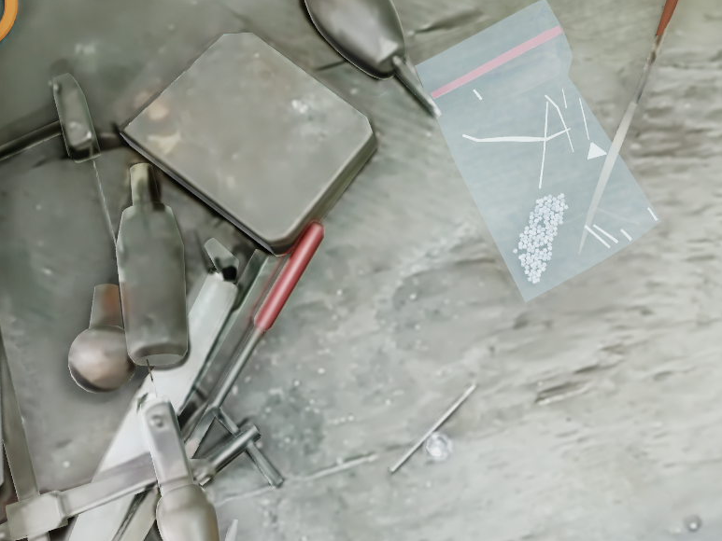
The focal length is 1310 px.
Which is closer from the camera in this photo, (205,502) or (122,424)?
(205,502)

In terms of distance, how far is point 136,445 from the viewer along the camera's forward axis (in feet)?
1.617

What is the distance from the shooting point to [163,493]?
465 millimetres

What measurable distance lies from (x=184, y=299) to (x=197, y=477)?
6.6 cm

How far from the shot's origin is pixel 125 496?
47.7 centimetres

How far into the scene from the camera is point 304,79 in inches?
19.92

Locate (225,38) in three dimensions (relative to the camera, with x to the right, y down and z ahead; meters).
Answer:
(-0.053, -0.092, 0.515)

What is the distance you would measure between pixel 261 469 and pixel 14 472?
92mm

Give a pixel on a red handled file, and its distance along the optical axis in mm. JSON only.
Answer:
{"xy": [272, 299], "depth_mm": 493}

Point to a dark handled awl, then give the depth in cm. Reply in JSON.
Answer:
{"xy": [376, 51], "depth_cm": 49.9}

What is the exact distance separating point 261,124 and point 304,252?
53 millimetres

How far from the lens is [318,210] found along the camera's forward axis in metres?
0.497

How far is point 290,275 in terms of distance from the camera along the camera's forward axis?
49.4 cm

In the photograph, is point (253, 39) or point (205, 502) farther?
point (253, 39)

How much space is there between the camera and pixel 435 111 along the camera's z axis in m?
0.503

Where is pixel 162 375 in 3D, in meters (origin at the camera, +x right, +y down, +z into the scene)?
(-0.076, 0.040, 0.499)

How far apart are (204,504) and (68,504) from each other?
0.177ft

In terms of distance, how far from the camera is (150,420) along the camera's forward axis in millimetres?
472
